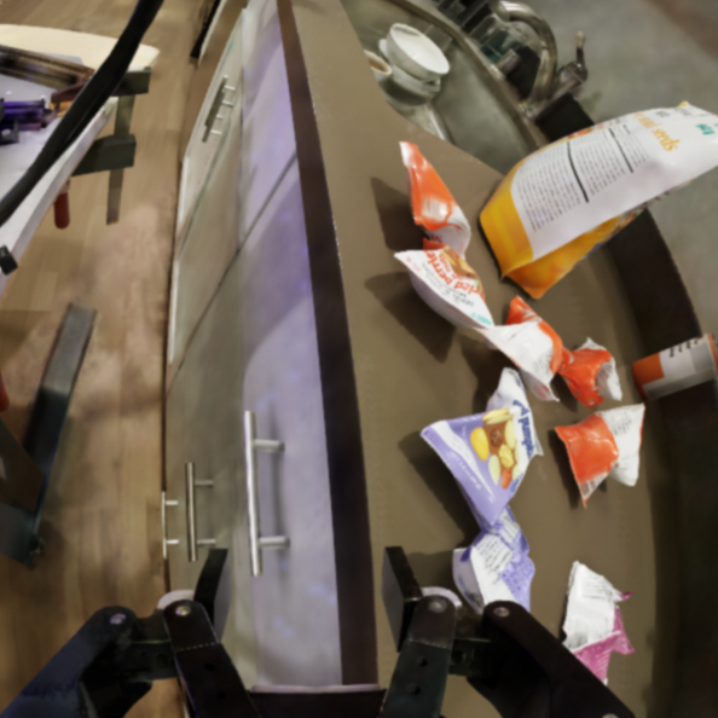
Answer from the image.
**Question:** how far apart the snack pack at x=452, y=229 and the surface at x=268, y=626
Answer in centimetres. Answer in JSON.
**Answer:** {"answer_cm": 36.4}

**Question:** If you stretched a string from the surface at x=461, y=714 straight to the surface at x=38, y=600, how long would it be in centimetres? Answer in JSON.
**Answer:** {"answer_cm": 98.9}

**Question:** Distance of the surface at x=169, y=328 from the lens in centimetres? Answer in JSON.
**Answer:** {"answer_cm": 99.7}

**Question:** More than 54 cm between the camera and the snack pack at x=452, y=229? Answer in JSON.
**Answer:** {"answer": false}

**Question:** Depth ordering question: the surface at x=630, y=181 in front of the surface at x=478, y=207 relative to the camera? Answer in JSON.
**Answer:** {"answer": true}

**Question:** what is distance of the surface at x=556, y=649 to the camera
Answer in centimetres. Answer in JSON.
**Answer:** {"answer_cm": 8.3}

